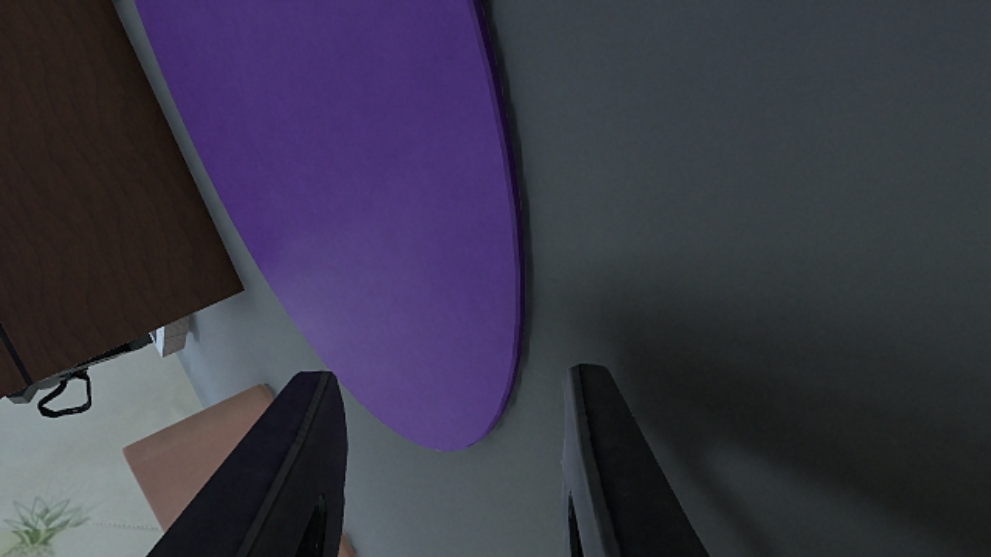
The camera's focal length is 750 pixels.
Check whether the disc near (381, 184) sits less than 1 inch away from the jaw tips. -> no
So is the spot at (352, 390) left of the fingers, or right of them? -> left
lateral delta fingertips to the spot at (99, 96) -> left by 5.5 inches
Which way to the spot at (618, 132) from the tool tip, left or right? -> right
